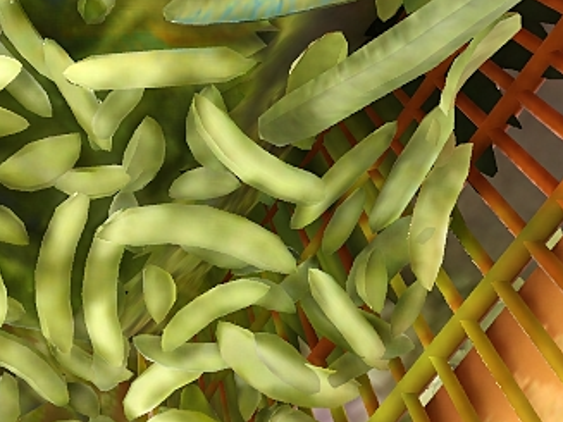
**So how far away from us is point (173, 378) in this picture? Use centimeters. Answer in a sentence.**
Point (173, 378) sits about 29.7 centimetres away.

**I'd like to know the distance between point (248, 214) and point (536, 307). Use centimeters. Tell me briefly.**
Close to 18.6 centimetres.

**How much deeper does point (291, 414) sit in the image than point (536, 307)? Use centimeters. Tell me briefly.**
6.1 centimetres behind.

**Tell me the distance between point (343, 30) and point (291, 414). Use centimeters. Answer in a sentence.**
That's roughly 13.4 centimetres.

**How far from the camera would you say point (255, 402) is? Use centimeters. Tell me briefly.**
Maybe 30.6 centimetres.

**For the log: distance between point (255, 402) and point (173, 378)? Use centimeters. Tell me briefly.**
2.9 centimetres

